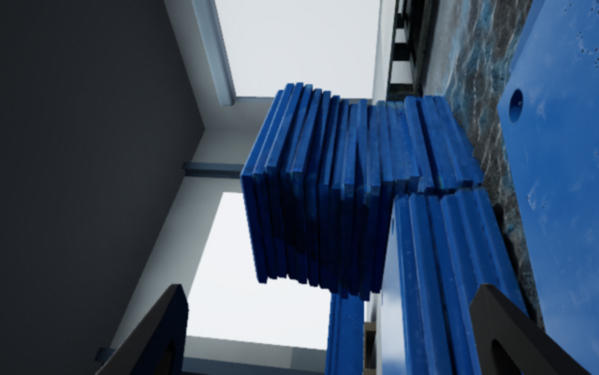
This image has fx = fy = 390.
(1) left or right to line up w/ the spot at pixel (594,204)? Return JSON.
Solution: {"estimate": "right"}
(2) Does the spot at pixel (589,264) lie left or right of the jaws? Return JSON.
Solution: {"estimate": "right"}
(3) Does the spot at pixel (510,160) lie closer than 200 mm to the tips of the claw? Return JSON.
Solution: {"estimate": false}
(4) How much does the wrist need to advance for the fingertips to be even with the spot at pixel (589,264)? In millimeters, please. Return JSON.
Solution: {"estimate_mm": 114}
